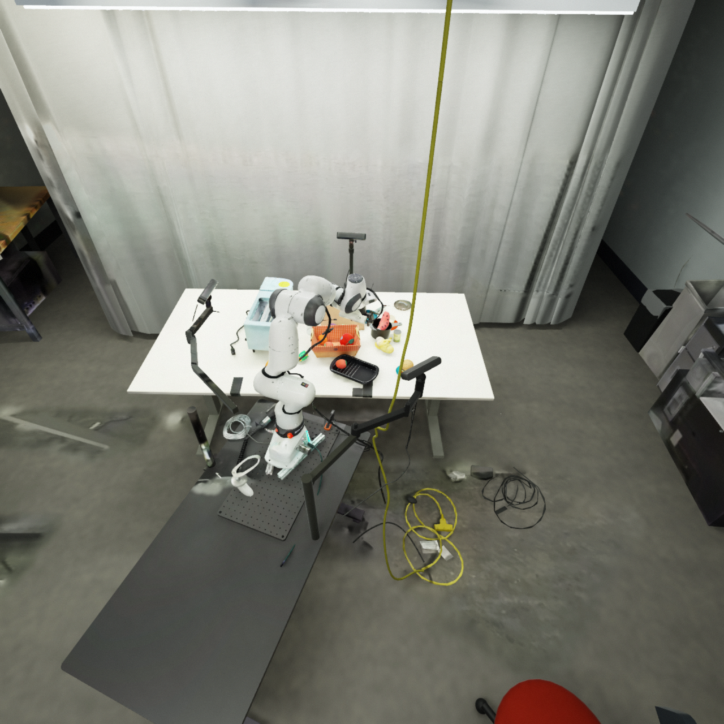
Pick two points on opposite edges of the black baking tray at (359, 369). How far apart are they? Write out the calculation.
Real size ≈ 25.6 cm
Opposite edges: (332, 361), (376, 377)
Size in pixels = √((376 - 332)² + (377 - 361)²) = 47 px
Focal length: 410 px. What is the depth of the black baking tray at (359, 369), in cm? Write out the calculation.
Distance = focal length × real size / size in pixels = 410 × 25.6 / 47 = 223.3 cm
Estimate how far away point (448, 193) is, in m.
2.841
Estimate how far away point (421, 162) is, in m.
2.675
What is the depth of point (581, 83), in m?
2.413
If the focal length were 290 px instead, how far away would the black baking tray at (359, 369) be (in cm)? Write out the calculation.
Distance = focal length × real size / size in pixels = 290 × 25.6 / 47 = 158.0 cm
